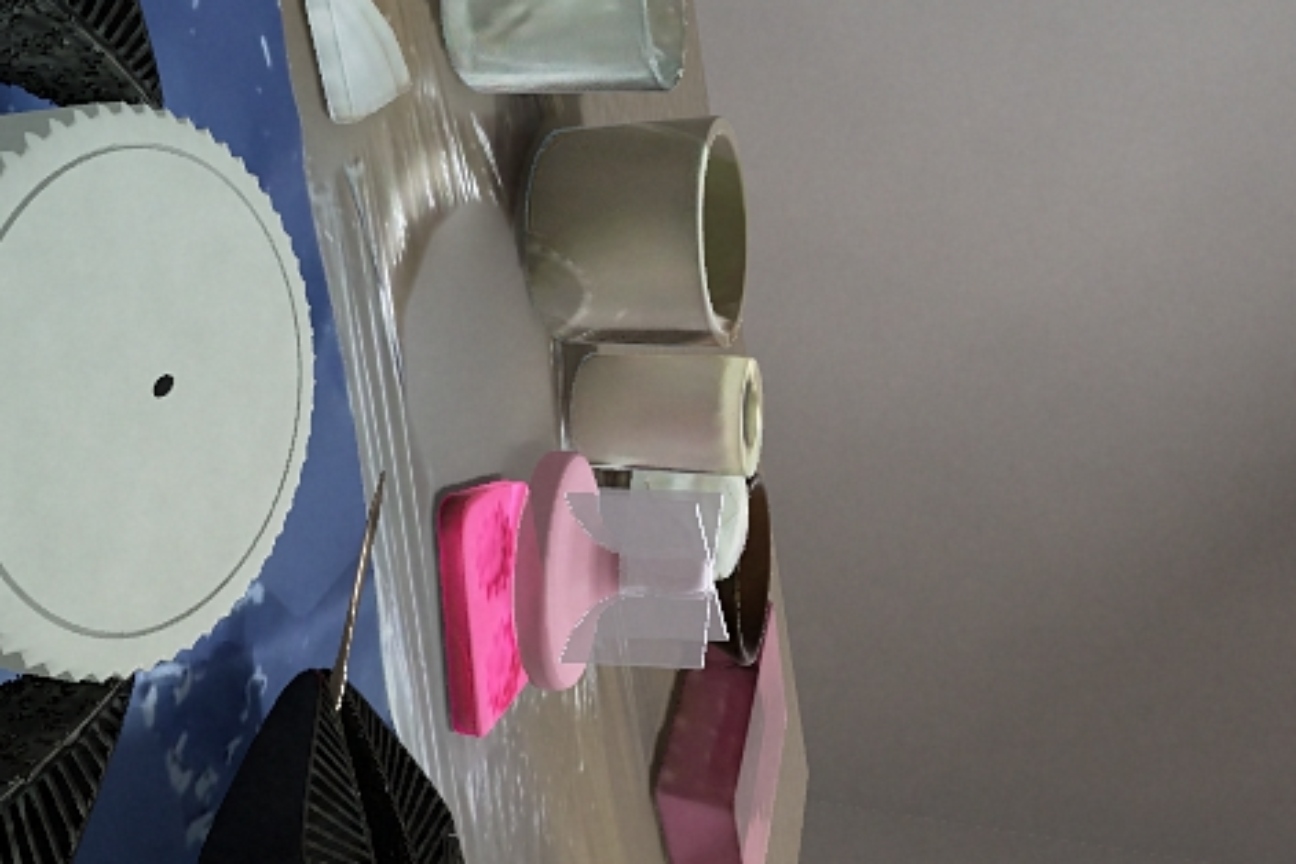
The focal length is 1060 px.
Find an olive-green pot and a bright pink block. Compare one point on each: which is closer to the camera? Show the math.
Olive-green pot: pixel (620, 276), depth ~ 41.3 cm
Bright pink block: pixel (485, 526), depth ~ 36.6 cm
Compare the depths: 36.6 < 41.3
Answer: bright pink block
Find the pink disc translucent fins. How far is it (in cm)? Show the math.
Pixel: (603, 573)
Edges: (515, 572), (712, 564)
Apparent span = sqrt((712 - 515)**2 + (572 - 564)**2) = 197 px
True span ~ 7.6 cm
Depth = focal length * true span / apparent span = 1060 * 7.6 / 197 = 40.9 cm
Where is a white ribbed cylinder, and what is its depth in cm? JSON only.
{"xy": [31, 463], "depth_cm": 14.3}
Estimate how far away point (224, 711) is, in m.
0.247
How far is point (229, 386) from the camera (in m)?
0.183
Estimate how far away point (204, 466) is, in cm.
17.6
